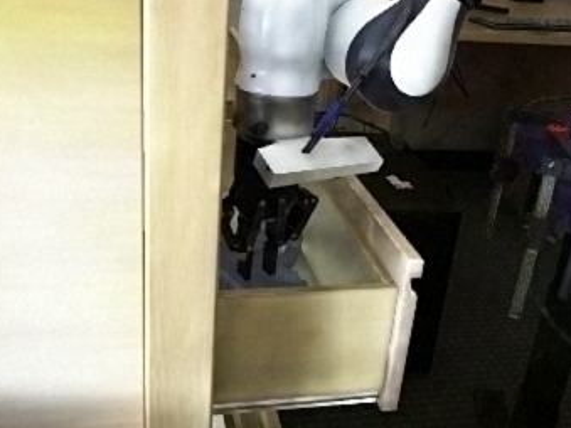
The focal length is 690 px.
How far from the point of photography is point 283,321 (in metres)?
0.73

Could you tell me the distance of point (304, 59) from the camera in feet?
2.21

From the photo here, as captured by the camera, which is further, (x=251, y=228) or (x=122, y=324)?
(x=251, y=228)

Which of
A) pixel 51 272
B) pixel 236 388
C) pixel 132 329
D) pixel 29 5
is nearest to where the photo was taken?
pixel 29 5

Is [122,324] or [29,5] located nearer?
[29,5]

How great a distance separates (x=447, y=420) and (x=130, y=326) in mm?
1193

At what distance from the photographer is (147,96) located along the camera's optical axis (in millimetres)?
490

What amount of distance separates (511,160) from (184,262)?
2.593 feet

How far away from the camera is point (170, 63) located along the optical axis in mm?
483

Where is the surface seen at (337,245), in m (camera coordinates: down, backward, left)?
(0.042, -0.919, -0.070)

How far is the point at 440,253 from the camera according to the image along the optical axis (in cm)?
157.3

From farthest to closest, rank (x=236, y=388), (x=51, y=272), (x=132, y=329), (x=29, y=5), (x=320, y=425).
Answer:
1. (x=320, y=425)
2. (x=236, y=388)
3. (x=132, y=329)
4. (x=51, y=272)
5. (x=29, y=5)

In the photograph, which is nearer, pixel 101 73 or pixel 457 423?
pixel 101 73

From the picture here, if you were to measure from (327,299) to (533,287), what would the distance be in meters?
0.49

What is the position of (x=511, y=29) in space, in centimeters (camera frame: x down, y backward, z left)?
(-53.7, -198.1, -65.6)

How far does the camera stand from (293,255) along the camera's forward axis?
1015mm

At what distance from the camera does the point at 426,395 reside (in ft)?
5.49

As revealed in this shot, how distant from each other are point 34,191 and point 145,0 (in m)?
0.17

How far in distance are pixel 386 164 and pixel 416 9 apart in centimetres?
116.7

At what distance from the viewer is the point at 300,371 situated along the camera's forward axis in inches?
30.18

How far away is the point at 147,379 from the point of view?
597mm

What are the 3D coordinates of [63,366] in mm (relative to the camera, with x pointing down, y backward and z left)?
(130, -589, 190)

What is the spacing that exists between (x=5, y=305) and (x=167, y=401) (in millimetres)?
162
